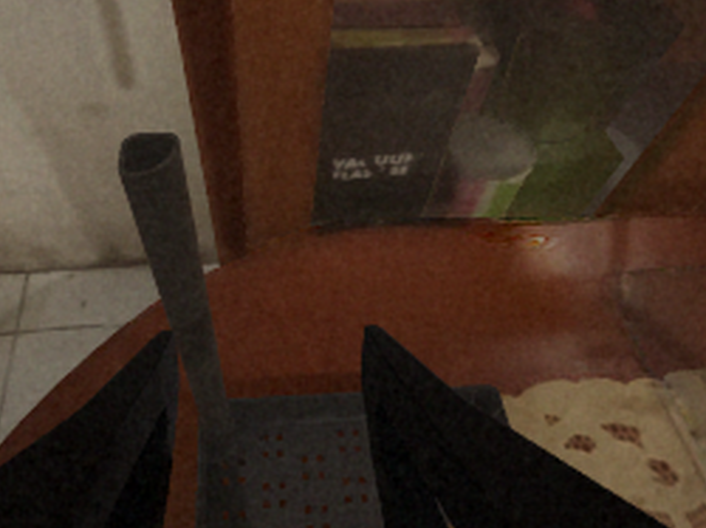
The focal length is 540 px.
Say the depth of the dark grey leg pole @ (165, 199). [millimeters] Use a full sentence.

The depth of the dark grey leg pole @ (165, 199) is 124 mm.

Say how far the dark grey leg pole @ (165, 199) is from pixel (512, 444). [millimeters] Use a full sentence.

As the crow flies, the dark grey leg pole @ (165, 199) to pixel (512, 444) is 90 mm.

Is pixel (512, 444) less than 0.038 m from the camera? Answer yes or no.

no

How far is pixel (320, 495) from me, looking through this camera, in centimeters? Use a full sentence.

Pixel (320, 495) sits 30.3 cm from the camera.

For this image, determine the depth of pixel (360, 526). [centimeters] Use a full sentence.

From the lens, pixel (360, 526) is about 29.9 cm away.

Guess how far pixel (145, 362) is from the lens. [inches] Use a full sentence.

In camera coordinates, pixel (145, 362) has a depth of 3.5 in.

